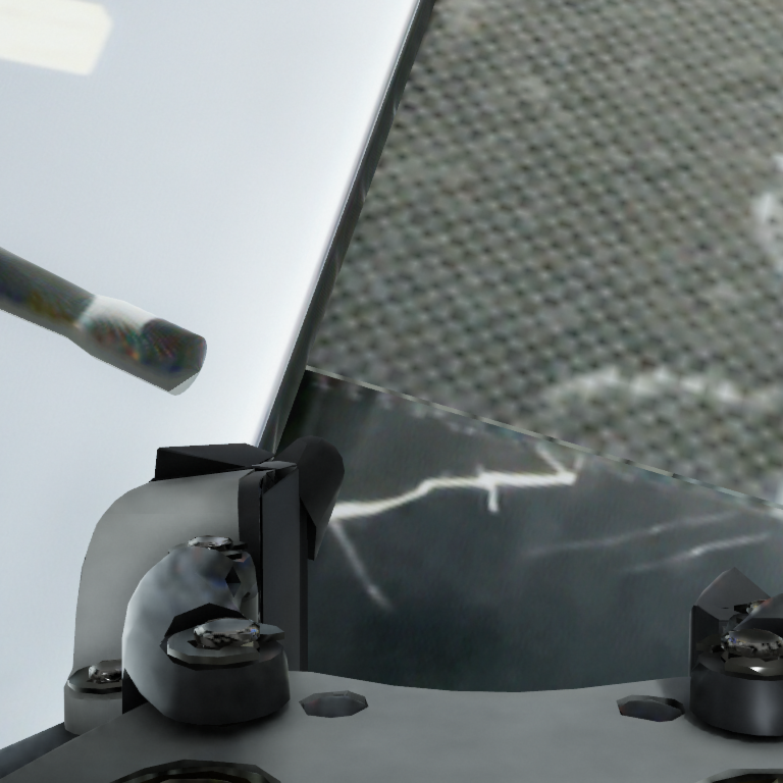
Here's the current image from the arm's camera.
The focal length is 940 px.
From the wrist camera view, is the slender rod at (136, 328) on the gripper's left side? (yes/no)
Yes.
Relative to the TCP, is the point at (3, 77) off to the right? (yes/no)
No.
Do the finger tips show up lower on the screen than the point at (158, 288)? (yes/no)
Yes.
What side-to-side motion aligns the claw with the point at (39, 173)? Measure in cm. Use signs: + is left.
+12.1
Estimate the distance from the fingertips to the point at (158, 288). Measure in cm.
12.9
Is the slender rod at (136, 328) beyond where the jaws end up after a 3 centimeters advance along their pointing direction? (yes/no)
Yes.
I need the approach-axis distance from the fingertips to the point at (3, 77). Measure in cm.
9.8
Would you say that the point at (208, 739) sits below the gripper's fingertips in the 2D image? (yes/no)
Yes.
